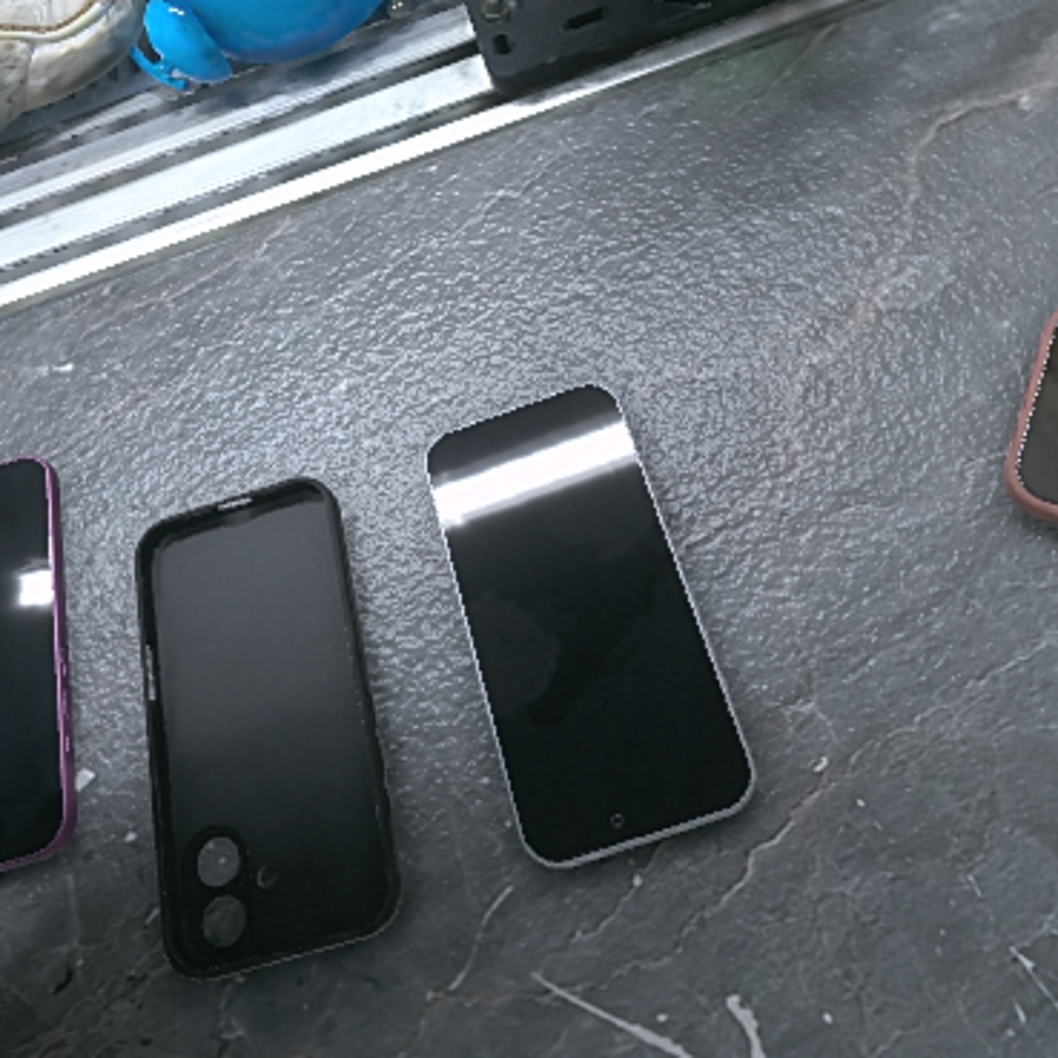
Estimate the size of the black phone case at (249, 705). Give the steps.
Actual size ≈ 15.3 cm
Endpoints: (217, 501), (290, 957)
Size in the image = √((290 − 217)² + (957 − 501)²) = 462 px
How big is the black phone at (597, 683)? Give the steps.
Actual size ≈ 14.6 cm
Endpoints: (506, 410), (650, 842)
Size in the image = √((650 − 506)² + (842 − 410)²) = 455 px
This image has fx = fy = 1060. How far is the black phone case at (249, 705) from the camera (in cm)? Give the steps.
Depth = focal length × actual size ÷ size in the image = 1060 × 15.3 ÷ 462 = 35.1 cm
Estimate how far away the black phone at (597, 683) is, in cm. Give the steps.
Depth = focal length × actual size ÷ size in the image = 1060 × 14.6 ÷ 455 = 34.0 cm
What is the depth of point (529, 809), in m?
0.31
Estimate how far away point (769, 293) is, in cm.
37.3
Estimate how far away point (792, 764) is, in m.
0.31
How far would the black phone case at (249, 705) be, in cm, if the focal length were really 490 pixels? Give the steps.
Depth = focal length × actual size ÷ size in the image = 490 × 15.3 ÷ 462 = 16.2 cm
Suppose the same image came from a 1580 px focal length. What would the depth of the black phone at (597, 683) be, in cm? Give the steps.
Depth = focal length × actual size ÷ size in the image = 1580 × 14.6 ÷ 455 = 50.7 cm
